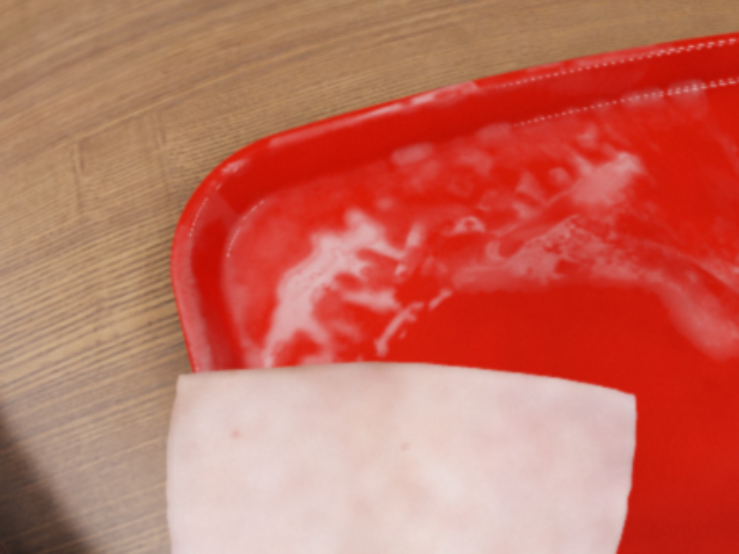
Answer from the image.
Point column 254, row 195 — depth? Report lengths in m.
Its depth is about 0.239 metres.
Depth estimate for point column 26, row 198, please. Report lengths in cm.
Its depth is about 25.3 centimetres.
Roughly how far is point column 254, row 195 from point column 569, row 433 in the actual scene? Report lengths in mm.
I get 187 millimetres.
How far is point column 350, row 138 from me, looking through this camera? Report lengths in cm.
Around 24.0 centimetres.
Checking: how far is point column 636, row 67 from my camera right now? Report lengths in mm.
I'd say 252 millimetres.
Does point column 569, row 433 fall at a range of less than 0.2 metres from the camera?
Yes
